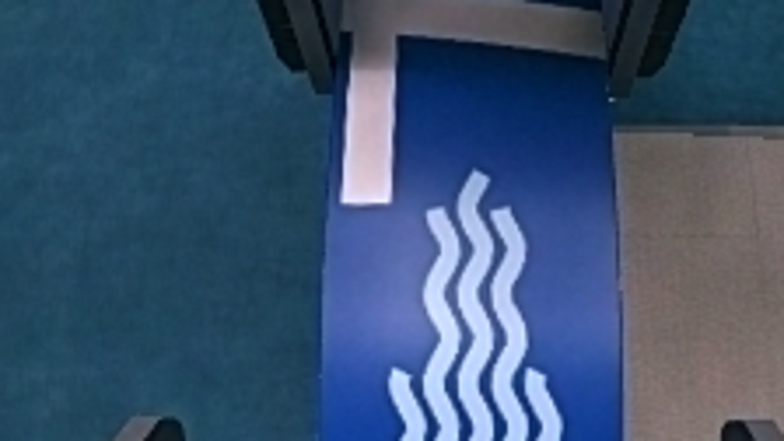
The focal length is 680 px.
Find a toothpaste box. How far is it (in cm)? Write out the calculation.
Pixel: (526, 411)
Opposite edges: (322, 285), (618, 285)
Apparent size = 618 − 322 = 296 px
True size ≈ 5.3 cm
Depth = focal length × true size / apparent size = 680 × 5.3 / 296 = 12.2 cm
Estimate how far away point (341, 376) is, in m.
0.12
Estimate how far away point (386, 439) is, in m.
0.12
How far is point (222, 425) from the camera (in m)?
0.28
